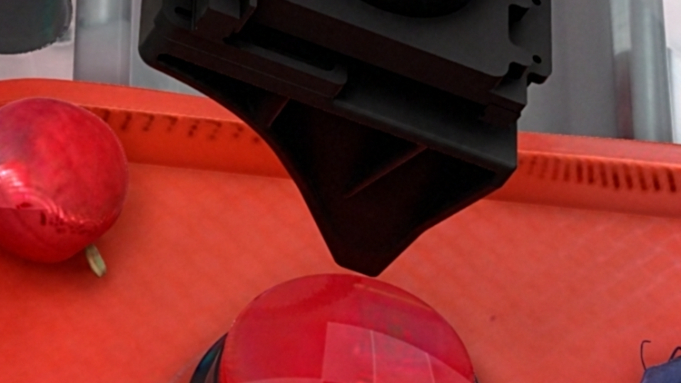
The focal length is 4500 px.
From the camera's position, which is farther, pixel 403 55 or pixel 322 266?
pixel 322 266

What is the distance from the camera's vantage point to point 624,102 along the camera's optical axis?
53.91 inches

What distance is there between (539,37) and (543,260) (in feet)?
0.657

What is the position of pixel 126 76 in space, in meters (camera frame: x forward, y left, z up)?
(1.348, 0.064, 0.034)

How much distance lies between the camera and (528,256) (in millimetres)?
1317

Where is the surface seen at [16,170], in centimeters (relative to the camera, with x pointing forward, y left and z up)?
(126.0, 9.1, 0.6)

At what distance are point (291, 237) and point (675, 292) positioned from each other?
0.113m

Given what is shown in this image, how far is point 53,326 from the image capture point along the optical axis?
127.3 cm

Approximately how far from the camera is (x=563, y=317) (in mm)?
1303

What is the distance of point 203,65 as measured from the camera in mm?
1094

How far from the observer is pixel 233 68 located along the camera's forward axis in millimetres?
1094

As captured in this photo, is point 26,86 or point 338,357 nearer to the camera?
point 338,357

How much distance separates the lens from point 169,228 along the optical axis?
1304mm

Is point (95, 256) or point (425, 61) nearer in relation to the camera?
point (425, 61)

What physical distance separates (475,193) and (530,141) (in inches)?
7.81

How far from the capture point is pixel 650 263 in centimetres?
132.2

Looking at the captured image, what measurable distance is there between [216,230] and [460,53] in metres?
0.221

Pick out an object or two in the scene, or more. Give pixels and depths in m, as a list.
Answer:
- round red toy (59, 165): 1.259 m
- red button (331, 382): 1.226 m
